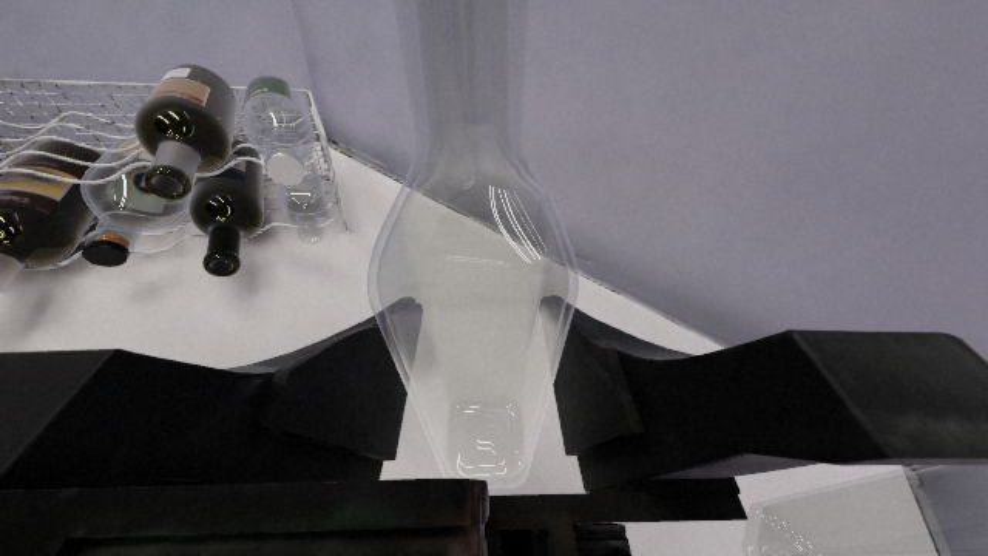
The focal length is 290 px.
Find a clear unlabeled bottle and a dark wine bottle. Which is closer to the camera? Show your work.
Clear unlabeled bottle: at (468, 209), depth ≈ 6.5 cm
Dark wine bottle: at (192, 111), depth ≈ 30.9 cm
Compare the depths: 6.5 < 30.9
Answer: clear unlabeled bottle
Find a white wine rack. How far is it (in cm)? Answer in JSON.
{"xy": [37, 139], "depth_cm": 32.4}
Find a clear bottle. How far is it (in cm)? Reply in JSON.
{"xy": [264, 118], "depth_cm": 33.5}
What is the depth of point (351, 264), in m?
0.426
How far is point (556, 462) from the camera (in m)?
0.280
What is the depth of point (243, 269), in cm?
39.0
